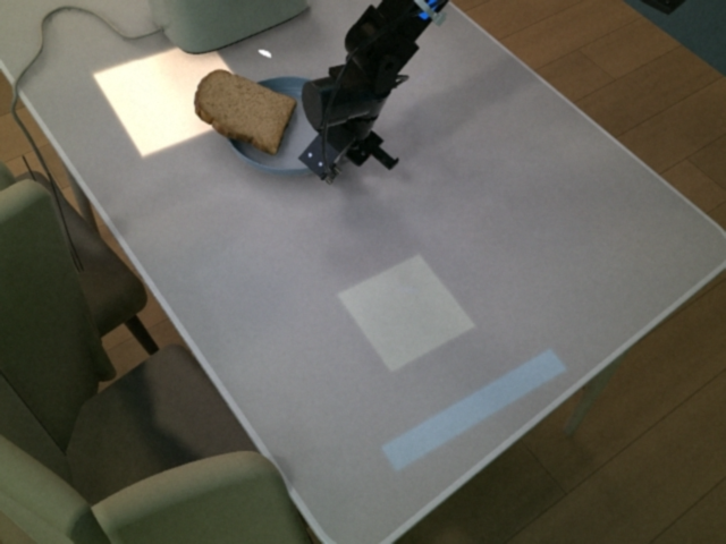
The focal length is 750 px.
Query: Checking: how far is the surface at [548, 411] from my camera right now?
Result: 99 cm
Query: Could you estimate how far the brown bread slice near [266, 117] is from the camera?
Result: 120 cm
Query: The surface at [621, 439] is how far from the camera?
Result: 177 cm
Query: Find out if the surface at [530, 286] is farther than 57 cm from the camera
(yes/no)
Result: yes
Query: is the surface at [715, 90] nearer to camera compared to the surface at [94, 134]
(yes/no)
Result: no
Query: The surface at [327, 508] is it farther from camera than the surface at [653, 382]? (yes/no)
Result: no
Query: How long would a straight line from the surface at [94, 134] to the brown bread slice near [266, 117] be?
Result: 28 cm
